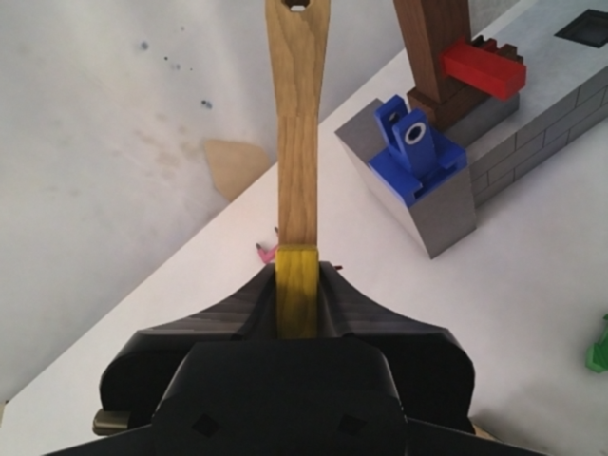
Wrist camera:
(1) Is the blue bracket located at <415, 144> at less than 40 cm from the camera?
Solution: yes
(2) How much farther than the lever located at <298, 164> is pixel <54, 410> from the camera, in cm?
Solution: 39.6 cm
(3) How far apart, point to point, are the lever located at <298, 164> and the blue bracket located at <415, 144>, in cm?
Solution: 12.9 cm
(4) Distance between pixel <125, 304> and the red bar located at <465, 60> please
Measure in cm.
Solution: 59.4 cm
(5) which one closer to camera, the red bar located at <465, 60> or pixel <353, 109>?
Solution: the red bar located at <465, 60>
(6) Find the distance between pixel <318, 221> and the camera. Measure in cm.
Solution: 41.4 cm
